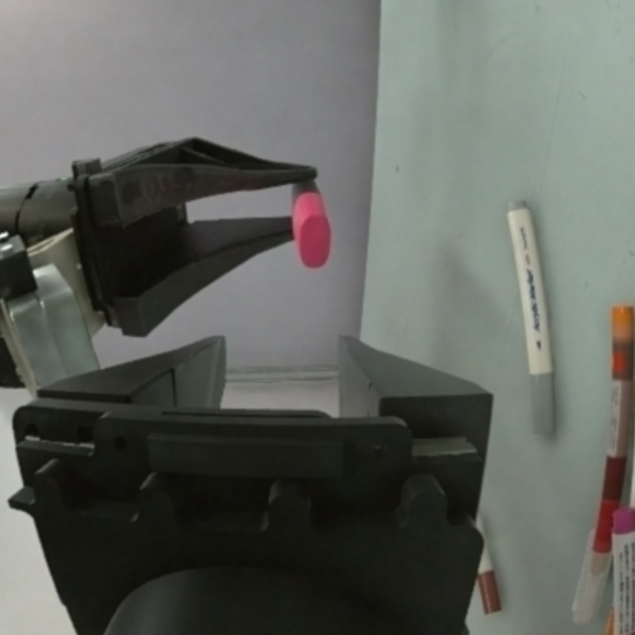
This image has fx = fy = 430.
1. Now find how far the pink highlighter cap at (319, 233) is from pixel (104, 214). (Unit: centimeters)
Straight line: 9.0 cm.
2. Depth check: is the pink highlighter cap at (319, 233) in front of pixel (32, 111) from the camera's point of view? Return a boolean.
true
3. Pixel (593, 173) or pixel (489, 88): which one is nearer the camera?
Pixel (593, 173) is closest.
4. is pixel (104, 214) nearer to camera compared to pixel (120, 389)
Return a boolean.
false
5. Which object lies further away from the lens, pixel (356, 105) or pixel (207, 14)?
It would be pixel (356, 105).
6. From pixel (120, 389), how far is pixel (593, 173)? (Unit: centimeters)
Just about 19.2 cm.
